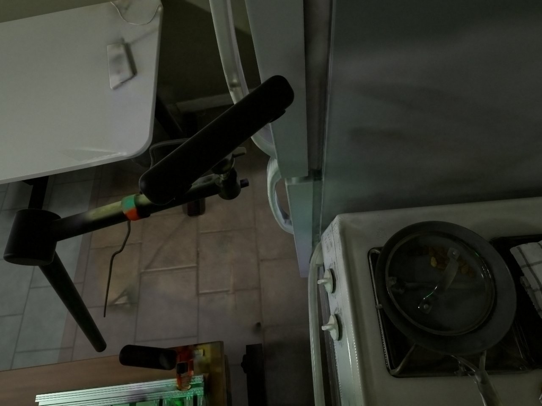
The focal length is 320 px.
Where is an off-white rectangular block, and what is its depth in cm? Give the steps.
Position in the image: (124, 67)
Edges: (108, 66), (130, 65)
Size in pixels = √((130 − 108)² + (66 − 65)²) = 22 px
Physical size ≈ 8.4 cm
Distance = focal length × physical size / size in pixels = 320 × 8.4 / 22 = 122.2 cm
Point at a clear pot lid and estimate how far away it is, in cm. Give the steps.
Position in the image: (433, 271)
Edges: (423, 330), (455, 236)
Size in pixels = √((455 − 423)² + (330 − 236)²) = 99 px
Physical size ≈ 16.8 cm
Distance = focal length × physical size / size in pixels = 320 × 16.8 / 99 = 54.3 cm
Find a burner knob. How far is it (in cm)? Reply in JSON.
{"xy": [330, 273], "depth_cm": 64.4}
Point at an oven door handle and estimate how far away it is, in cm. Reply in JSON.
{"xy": [317, 382], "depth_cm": 64.4}
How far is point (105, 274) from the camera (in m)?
1.64
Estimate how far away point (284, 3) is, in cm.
26.5
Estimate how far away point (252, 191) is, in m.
1.72
